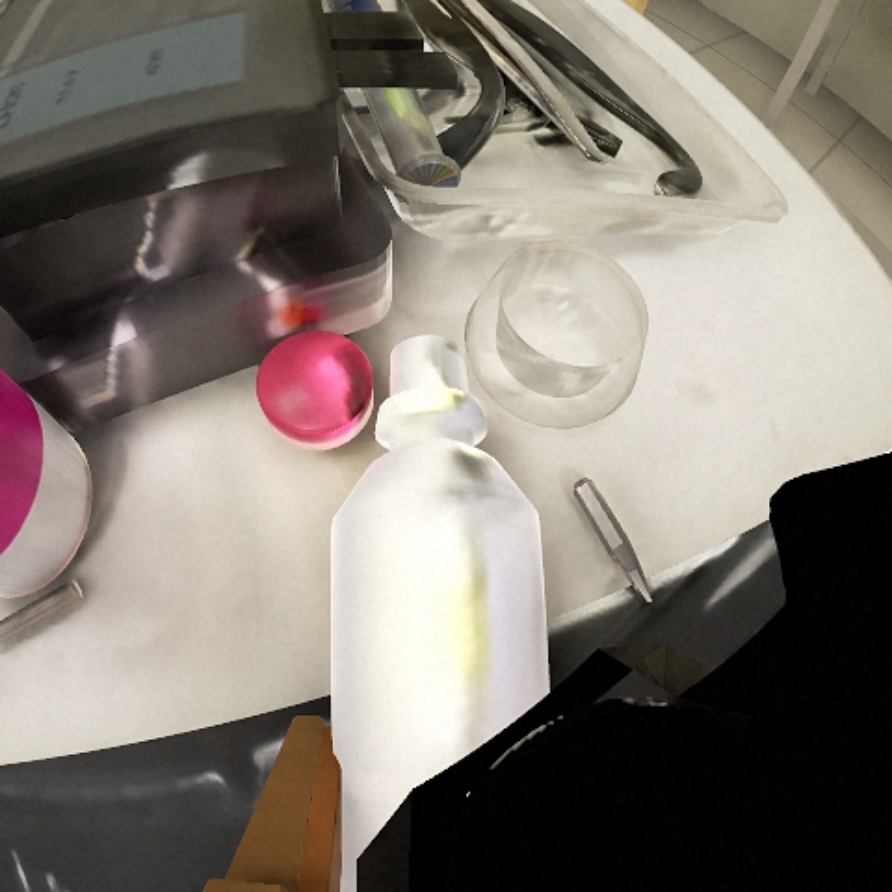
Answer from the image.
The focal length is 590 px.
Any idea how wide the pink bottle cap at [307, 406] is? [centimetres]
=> 2.2 cm.
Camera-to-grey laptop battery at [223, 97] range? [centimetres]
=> 7.2 cm.
